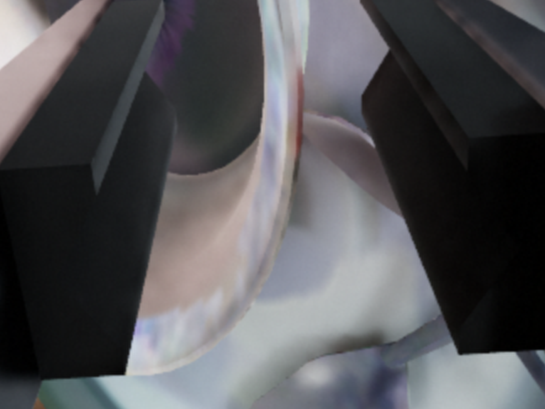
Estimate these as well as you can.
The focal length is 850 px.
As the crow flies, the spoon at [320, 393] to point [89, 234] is 5.7 in.
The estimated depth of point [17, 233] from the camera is 2.7 in.
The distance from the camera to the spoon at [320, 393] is 8.5 in.
